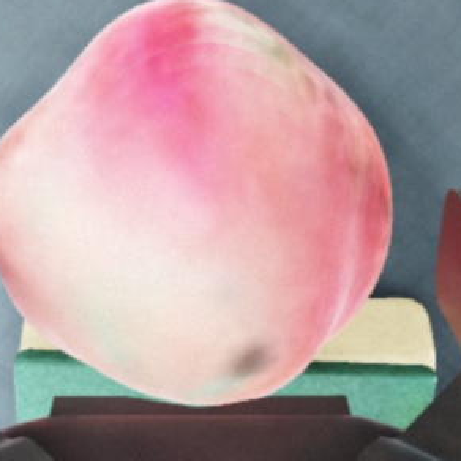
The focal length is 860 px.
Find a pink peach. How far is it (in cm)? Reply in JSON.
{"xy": [215, 232], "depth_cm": 12.3}
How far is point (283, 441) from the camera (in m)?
0.08
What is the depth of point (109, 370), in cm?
13.3
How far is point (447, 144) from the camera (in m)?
0.20
